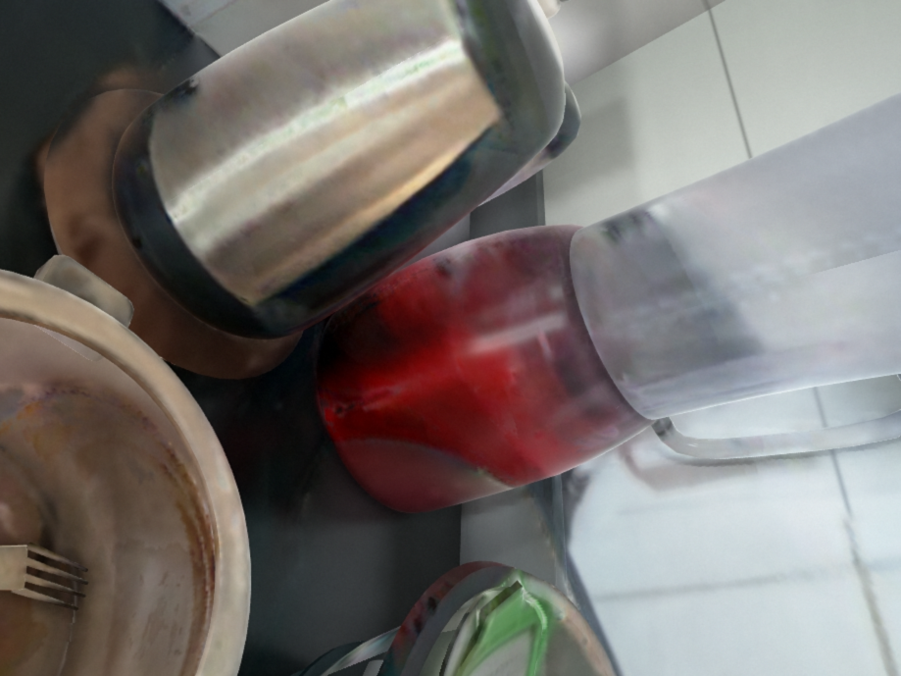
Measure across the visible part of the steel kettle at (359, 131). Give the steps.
Real size ≈ 26.0 cm
Endpoints: (145, 269), (544, 13)
Apparent size = sqrt((544 - 145)^2 + (269 - 13)^2) = 474 px
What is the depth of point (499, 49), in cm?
32.3
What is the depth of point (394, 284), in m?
0.56
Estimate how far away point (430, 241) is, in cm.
42.1
